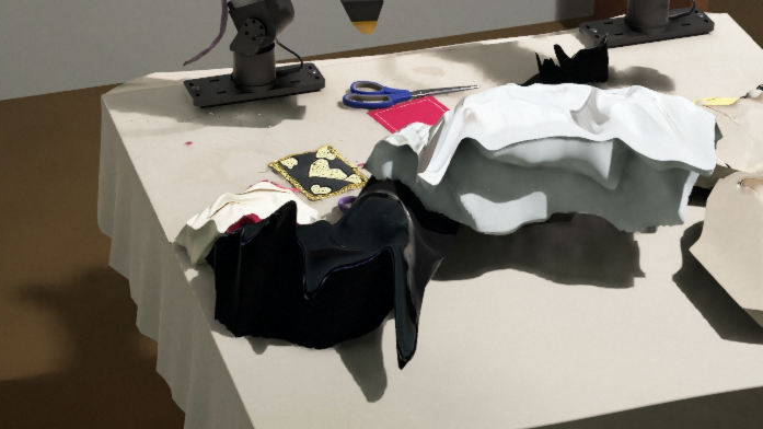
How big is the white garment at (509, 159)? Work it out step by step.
Real span ≈ 44.6 cm
Endpoints: (368, 159), (715, 159)
Span in pixels = 715 - 368 = 347 px
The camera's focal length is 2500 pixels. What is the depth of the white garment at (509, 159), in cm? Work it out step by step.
Depth = focal length · real span / span in pixels = 2500 · 44.6 / 347 = 321.3 cm
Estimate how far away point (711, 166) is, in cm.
312.2
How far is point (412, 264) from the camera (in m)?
3.067
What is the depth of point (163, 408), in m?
4.246
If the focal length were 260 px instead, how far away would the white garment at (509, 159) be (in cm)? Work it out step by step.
Depth = focal length · real span / span in pixels = 260 · 44.6 / 347 = 33.4 cm
